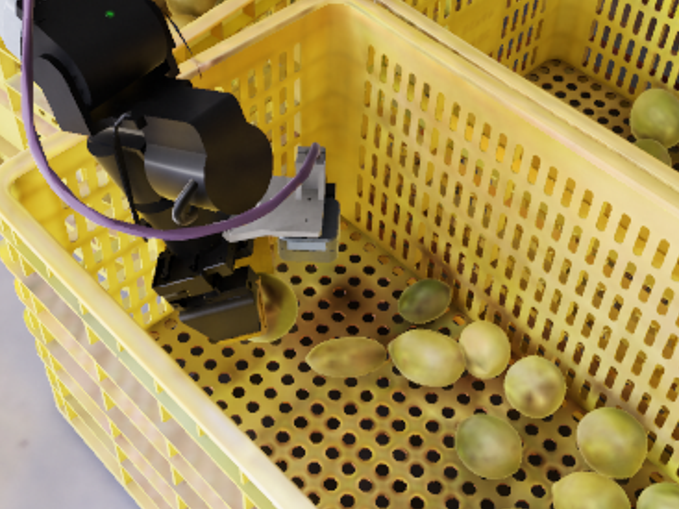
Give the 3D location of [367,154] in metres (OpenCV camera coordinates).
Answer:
(0.025, -0.090, 0.933)

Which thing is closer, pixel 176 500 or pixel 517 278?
pixel 176 500

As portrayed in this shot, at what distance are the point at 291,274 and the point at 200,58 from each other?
263mm

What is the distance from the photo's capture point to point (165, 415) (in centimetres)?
64.2

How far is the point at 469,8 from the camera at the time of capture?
996 millimetres

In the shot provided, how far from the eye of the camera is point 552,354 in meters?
0.888

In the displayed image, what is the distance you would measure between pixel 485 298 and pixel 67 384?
1.180 feet

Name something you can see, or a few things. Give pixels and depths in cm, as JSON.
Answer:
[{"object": "fruit", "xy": [494, 441], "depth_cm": 82.2}]

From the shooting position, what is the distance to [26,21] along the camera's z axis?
1.970 feet

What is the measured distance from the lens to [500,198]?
2.708 ft

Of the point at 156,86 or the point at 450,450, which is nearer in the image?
the point at 156,86

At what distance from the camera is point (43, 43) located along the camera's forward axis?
61.6 centimetres

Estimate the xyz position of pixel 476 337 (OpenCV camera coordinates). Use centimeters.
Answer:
(11.4, 6.8, 88.7)

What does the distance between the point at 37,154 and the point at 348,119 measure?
396 millimetres

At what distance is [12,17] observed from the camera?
622mm

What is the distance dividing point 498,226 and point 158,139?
336 millimetres

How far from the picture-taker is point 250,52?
2.644 ft

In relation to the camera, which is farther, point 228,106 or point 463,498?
point 463,498
